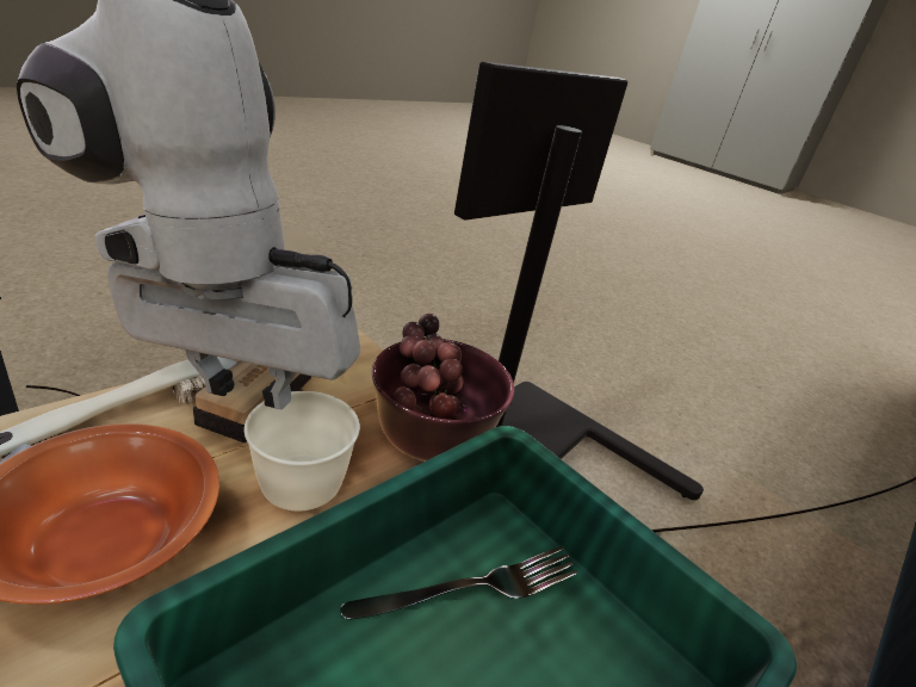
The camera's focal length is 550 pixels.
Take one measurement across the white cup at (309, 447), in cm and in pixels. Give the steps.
Actual size ≈ 8.8 cm
Edges: (253, 464), (358, 434)
Size in pixels = √((358 - 253)² + (464 - 434)²) = 109 px
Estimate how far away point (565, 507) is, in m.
0.472
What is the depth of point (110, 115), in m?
0.341
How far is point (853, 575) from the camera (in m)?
1.128
